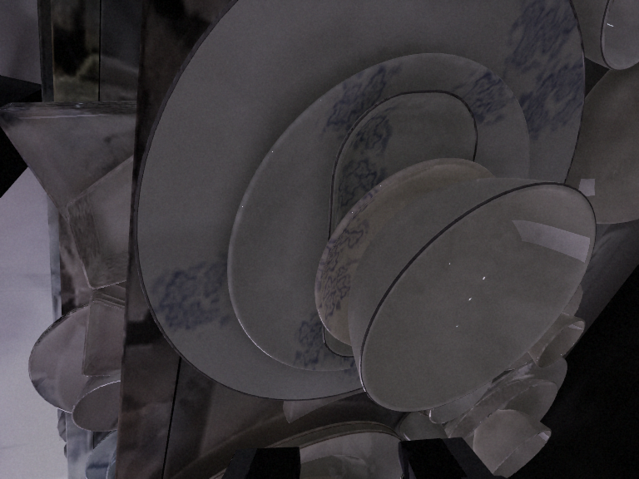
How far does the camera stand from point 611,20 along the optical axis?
0.673 ft

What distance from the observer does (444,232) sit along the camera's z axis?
105 millimetres

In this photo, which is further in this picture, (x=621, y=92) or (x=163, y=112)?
(x=621, y=92)

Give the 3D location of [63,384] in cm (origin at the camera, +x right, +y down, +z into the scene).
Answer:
(-42.0, 23.8, 54.3)

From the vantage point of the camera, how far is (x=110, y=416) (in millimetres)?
511

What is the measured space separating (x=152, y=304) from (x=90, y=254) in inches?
13.28

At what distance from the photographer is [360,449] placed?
301 mm

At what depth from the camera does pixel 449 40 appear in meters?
0.152

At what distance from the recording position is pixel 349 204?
17.0 cm

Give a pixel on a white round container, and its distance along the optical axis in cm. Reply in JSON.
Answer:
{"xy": [434, 319], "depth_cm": 19.5}

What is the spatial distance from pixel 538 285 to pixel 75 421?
58.6 centimetres

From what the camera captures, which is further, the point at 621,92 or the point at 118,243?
the point at 118,243

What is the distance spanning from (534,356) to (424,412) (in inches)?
4.47

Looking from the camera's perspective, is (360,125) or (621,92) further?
(621,92)

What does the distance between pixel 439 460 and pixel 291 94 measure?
5.04 inches

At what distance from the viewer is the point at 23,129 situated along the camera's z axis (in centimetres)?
35.6

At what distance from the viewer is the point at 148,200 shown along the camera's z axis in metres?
0.124

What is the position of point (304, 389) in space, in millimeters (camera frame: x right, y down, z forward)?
(-10, 103, 228)
